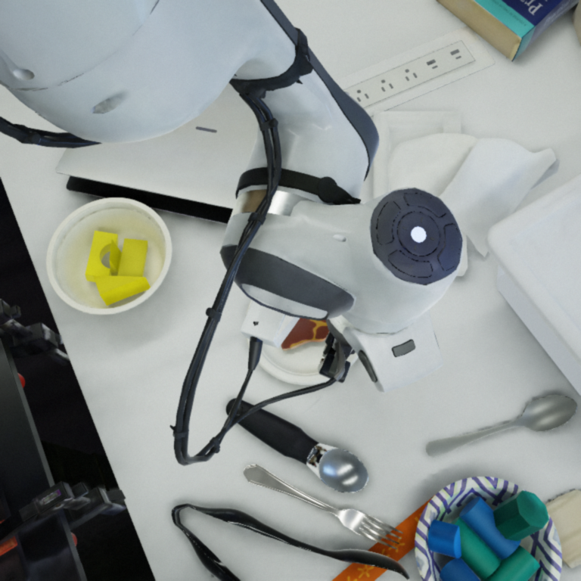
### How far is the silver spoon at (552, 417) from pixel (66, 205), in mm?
674 millimetres

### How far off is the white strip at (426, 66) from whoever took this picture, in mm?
947 millimetres

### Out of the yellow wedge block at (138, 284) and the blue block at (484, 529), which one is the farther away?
the yellow wedge block

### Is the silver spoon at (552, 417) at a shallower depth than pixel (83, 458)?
yep

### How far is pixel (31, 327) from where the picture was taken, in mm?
735 millimetres

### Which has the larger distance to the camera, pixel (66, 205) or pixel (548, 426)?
pixel (66, 205)

